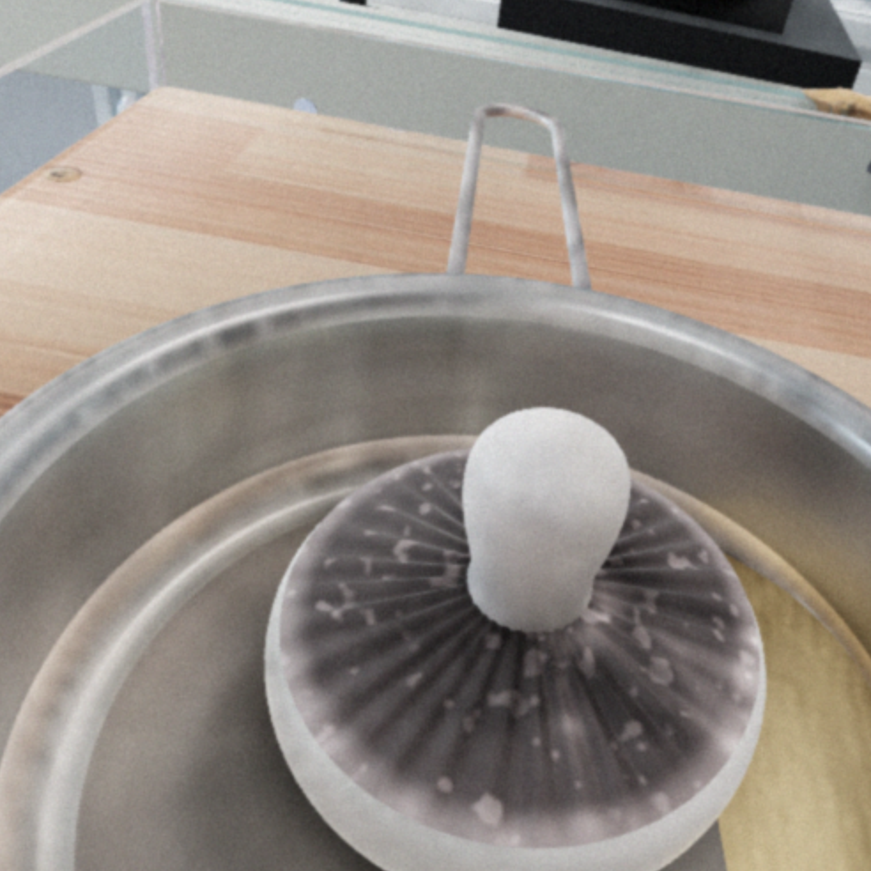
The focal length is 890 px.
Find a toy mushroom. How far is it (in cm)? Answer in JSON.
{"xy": [485, 585], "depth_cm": 7.3}
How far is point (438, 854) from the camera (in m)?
0.065
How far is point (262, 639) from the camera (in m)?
0.099
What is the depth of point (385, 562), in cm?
8.0
